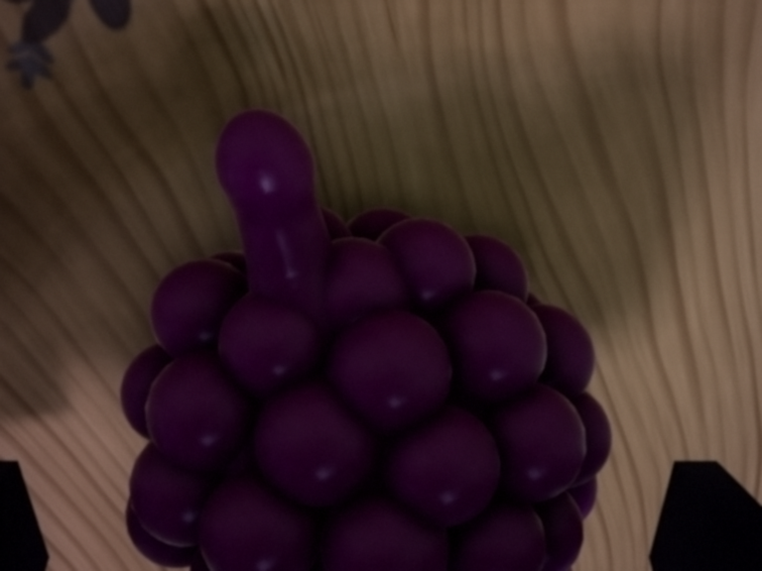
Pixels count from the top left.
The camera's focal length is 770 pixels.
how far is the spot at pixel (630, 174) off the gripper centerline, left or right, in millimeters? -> About 48 millimeters right.
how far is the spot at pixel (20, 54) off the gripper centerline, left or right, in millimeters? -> About 40 millimeters left.
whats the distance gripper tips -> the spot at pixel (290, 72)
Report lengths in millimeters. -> 65 millimeters.
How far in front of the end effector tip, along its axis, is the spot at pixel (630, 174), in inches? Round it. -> Roughly 2 inches ahead of the tips.
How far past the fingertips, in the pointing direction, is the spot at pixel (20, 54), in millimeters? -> About 18 millimeters along the axis.
